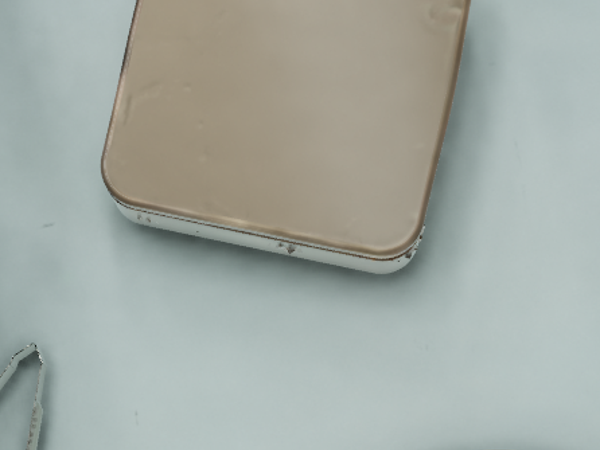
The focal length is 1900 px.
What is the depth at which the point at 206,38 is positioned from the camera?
3.585 ft

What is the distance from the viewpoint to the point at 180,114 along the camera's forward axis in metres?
1.086

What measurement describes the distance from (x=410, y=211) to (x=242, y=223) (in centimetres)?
9.5

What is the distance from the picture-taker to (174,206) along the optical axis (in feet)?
3.534

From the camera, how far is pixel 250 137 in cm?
108.3

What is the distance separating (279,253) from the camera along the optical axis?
3.724 feet

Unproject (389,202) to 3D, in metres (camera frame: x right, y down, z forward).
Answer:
(0.050, -0.013, 1.075)

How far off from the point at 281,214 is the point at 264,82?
0.251 feet

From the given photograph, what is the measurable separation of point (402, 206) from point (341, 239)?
0.130 feet

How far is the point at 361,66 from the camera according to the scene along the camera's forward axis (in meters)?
1.088

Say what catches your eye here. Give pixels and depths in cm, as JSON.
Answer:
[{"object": "brown box lid", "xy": [322, 20], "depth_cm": 109.3}, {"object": "metal cookie box", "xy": [244, 241], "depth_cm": 111.7}]

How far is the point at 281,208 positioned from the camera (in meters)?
1.076

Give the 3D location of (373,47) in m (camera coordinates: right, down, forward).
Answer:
(0.042, -0.101, 1.090)

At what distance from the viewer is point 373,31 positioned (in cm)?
109.1
